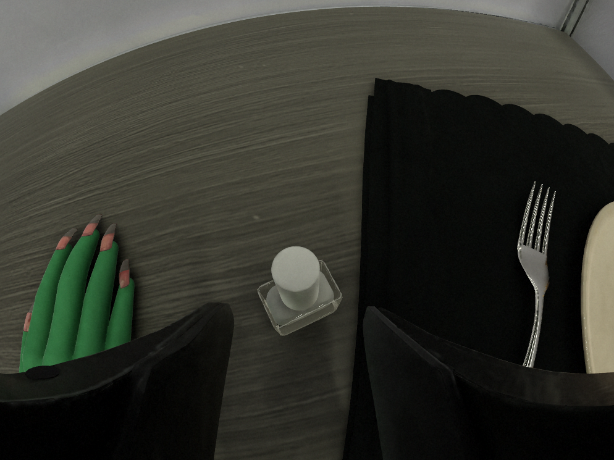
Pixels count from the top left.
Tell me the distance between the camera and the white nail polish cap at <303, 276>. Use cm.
9.8 centimetres
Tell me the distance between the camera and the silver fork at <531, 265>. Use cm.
15.2 centimetres
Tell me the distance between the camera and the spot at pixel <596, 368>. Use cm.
11.6 centimetres
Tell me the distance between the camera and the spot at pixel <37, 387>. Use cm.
2.7 centimetres
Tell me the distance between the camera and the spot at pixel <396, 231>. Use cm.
16.7 centimetres
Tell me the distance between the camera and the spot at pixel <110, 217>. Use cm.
18.2 centimetres
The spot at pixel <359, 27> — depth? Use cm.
28.1 centimetres
